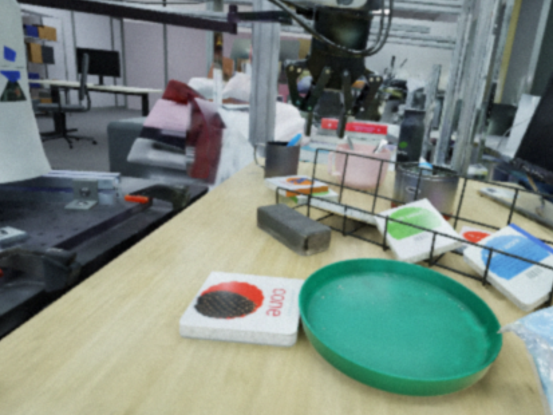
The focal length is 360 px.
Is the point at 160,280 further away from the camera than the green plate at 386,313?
yes
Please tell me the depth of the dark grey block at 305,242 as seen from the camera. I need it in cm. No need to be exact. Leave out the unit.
46
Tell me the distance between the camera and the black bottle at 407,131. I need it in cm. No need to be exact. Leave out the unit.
106
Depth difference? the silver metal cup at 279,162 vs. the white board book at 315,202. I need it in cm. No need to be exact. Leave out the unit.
24
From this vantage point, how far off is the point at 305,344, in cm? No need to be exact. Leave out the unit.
31
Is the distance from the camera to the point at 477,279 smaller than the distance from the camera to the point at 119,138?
yes
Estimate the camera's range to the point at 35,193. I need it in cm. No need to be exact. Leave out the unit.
61
